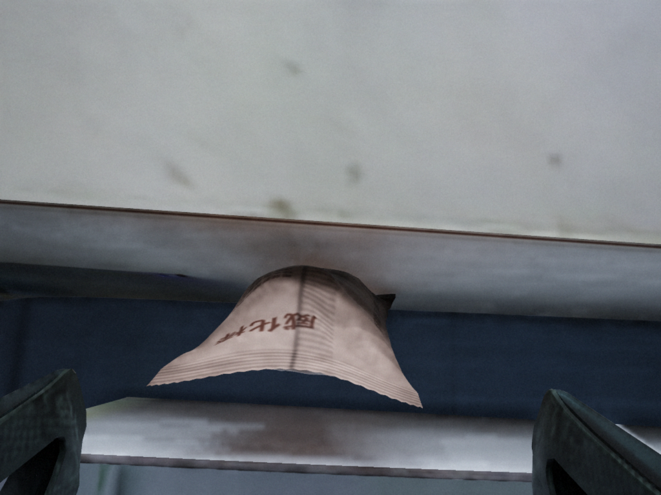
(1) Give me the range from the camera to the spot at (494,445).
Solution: 15.8 centimetres
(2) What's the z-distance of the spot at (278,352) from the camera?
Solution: 11.6 centimetres
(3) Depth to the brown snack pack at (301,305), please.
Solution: 13.0 centimetres
